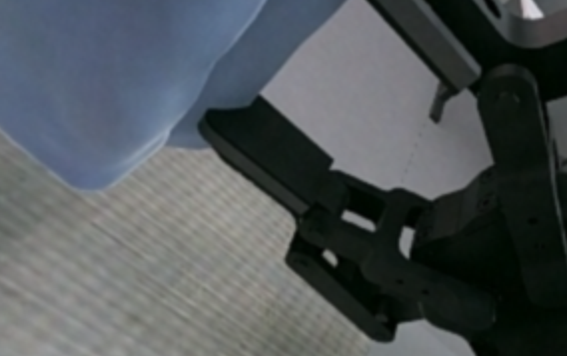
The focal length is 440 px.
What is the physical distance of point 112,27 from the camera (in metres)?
0.08

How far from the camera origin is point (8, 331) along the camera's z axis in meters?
0.21

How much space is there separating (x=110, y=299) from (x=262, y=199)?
136 millimetres

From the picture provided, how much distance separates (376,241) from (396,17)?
0.217ft

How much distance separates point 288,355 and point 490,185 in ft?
0.67

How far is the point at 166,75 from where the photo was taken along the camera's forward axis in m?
0.09

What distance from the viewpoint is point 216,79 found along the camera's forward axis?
11.6 centimetres

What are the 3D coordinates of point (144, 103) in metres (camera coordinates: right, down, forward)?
(-0.023, -0.012, 0.093)

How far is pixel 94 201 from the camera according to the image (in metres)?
0.28

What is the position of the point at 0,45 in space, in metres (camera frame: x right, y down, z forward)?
(-0.048, -0.021, 0.098)

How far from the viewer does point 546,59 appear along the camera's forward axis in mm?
84

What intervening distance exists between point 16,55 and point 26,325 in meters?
0.16

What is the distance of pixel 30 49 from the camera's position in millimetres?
93

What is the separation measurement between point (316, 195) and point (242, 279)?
175 mm

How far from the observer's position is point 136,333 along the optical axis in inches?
9.41

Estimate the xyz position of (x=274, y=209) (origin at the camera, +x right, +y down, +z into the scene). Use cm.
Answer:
(-0.2, 2.8, 35.0)

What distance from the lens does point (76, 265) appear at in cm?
24.8
